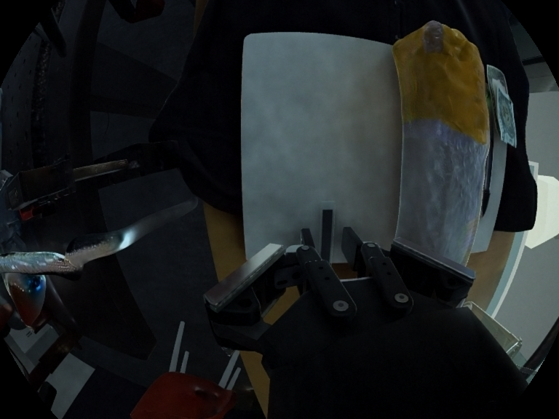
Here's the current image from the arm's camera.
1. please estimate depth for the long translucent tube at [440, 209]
about 10.4 cm
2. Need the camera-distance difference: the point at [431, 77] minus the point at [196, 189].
about -8.0 cm
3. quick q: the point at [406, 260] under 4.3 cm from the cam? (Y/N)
N
